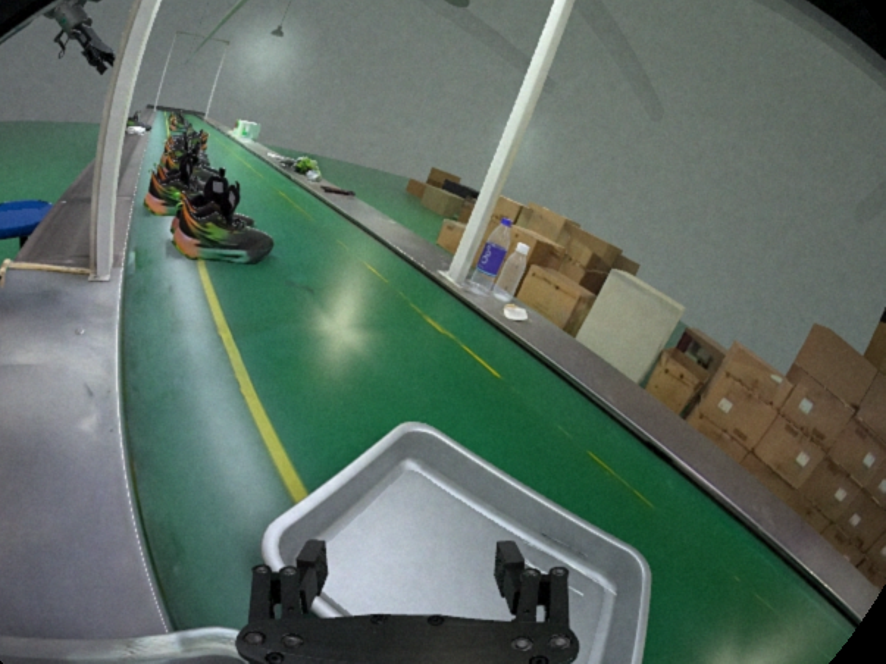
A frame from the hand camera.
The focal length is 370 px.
How far from the tips of my gripper is the spot at (206,544)? A rough figure will do. -> about 23 centimetres
Say whether the arm needs to shift left or right to align with the spot at (253,422). -> left
How far forward must the end effector still travel before its fingertips come level with the spot at (253,422)? A rough figure will do. -> about 27 centimetres
What is the depth value of the spot at (418,506)? A rough figure will do. -> about 37 centimetres
